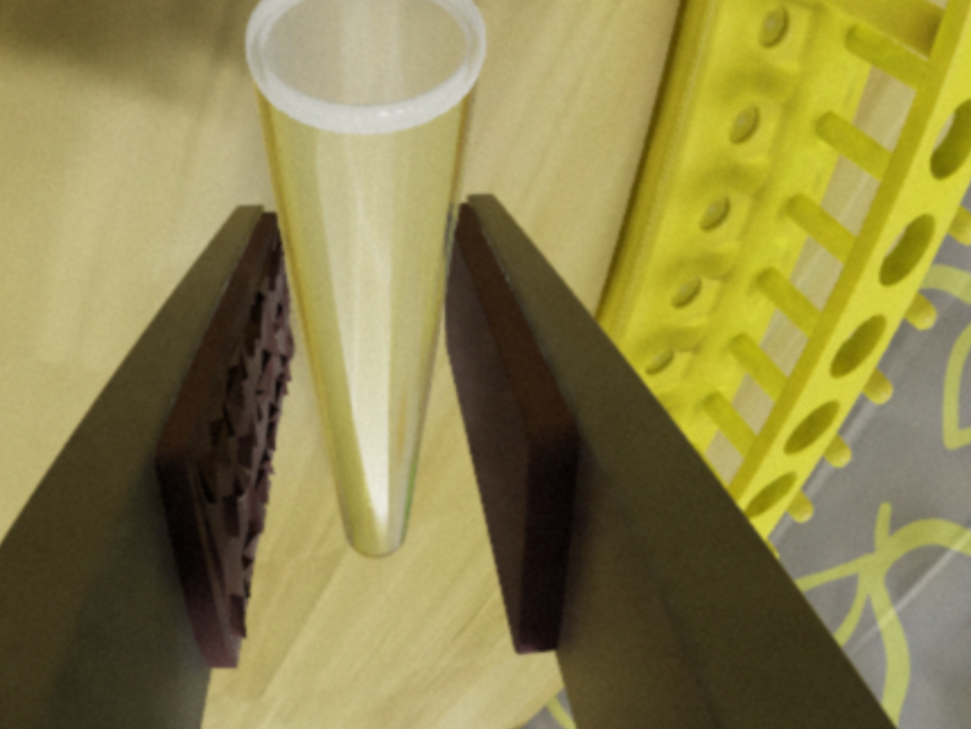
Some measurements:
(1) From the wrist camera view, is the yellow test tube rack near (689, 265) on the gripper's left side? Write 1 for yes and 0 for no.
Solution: 0
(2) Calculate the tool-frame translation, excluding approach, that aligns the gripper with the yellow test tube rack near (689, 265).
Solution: 10.3 centimeters right, 4.5 centimeters down
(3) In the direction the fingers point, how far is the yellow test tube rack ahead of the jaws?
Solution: ~13.1 centimeters
